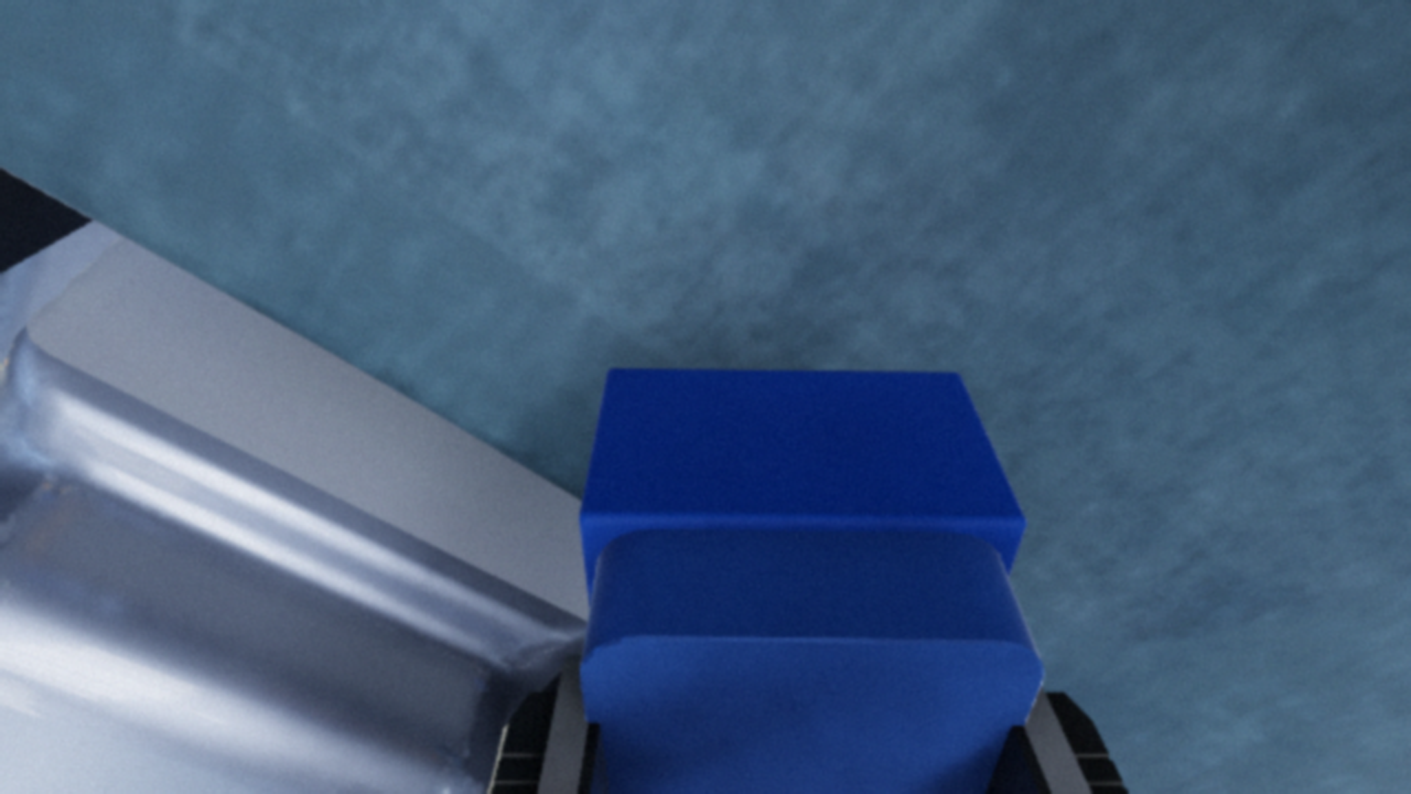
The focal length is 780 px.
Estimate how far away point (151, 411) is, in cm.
30.7
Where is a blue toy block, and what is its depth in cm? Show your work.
Pixel: (737, 647)
Endpoints: (586, 581), (1009, 581)
Apparent size = 1009 - 586 = 423 px
True size ≈ 5.7 cm
Distance = focal length · true size / apparent size = 780 · 5.7 / 423 = 10.5 cm
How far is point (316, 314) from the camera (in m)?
0.219
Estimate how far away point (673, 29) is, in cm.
17.9
